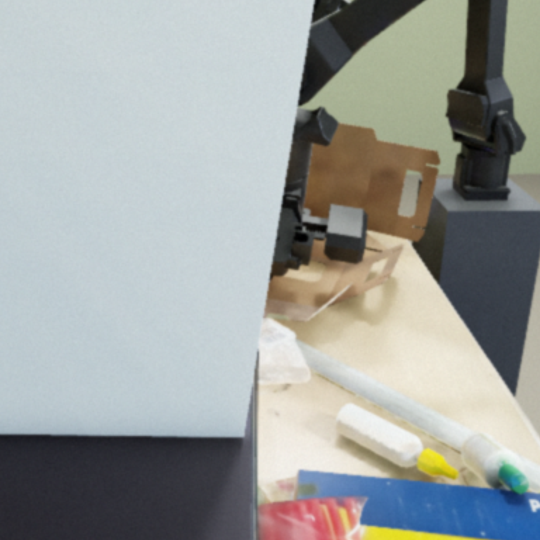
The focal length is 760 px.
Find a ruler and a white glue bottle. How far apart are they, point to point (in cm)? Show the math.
Ruler: at (416, 416), depth ≈ 60.6 cm
White glue bottle: at (370, 431), depth ≈ 56.1 cm
Difference across the image ≈ 4.6 cm
Depth difference = 60.6 − 56.1 = 4.5 cm
Straight-line distance = √(difference across the image² + depth difference²) = √(4.6² + 4.5²) = 6.4 cm
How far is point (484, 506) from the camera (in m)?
0.486
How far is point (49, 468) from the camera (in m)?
0.318
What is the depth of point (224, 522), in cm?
29.1
